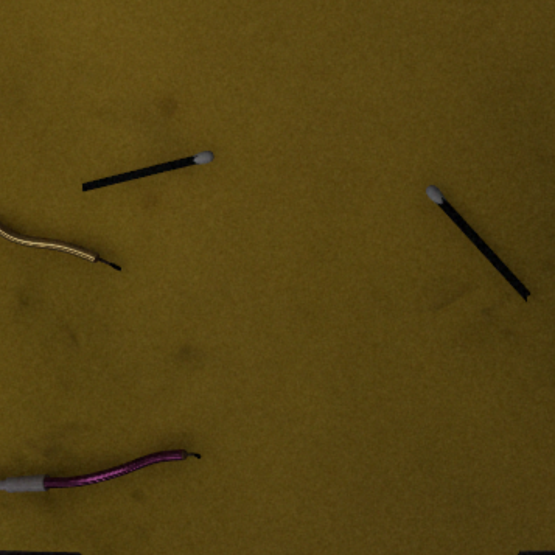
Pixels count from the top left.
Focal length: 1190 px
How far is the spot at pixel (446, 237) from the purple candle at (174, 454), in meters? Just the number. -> 0.116
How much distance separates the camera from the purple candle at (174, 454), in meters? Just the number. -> 0.390
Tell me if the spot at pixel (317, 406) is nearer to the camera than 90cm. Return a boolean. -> True
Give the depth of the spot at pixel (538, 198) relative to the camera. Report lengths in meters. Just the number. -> 0.334
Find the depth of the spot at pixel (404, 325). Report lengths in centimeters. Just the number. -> 35.9
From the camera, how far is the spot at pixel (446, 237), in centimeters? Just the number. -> 34.4
